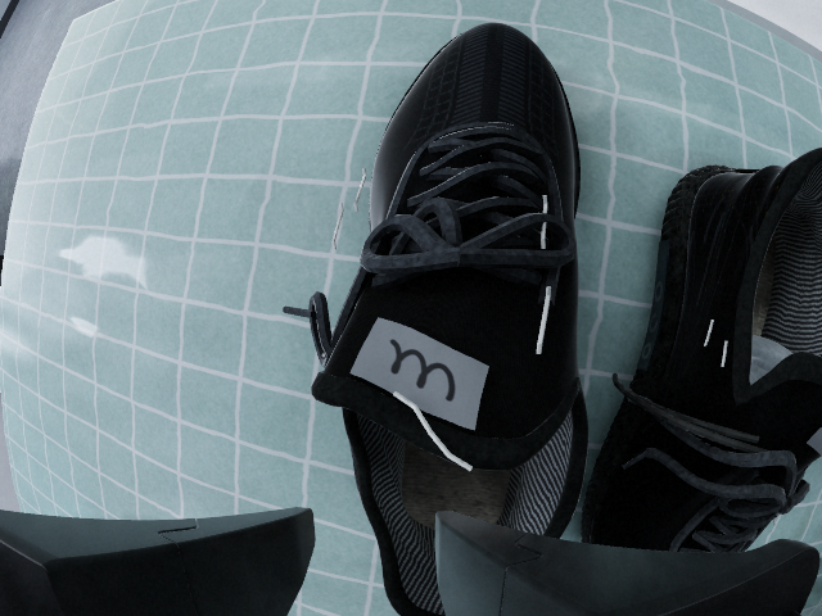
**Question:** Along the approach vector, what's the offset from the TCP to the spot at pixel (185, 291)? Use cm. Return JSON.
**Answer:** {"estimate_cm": 13.1}

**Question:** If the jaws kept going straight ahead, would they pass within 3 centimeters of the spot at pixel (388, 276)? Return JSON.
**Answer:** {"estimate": false}

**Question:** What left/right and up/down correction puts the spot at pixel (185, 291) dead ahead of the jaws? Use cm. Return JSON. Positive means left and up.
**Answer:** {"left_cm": 13.0, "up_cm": 6.6}

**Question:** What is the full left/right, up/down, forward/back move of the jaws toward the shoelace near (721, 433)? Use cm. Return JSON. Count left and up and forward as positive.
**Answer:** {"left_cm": -11.5, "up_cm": 1.0, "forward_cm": 1.6}

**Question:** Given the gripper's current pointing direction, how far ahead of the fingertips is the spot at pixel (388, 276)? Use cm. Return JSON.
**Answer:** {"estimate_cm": 2.0}

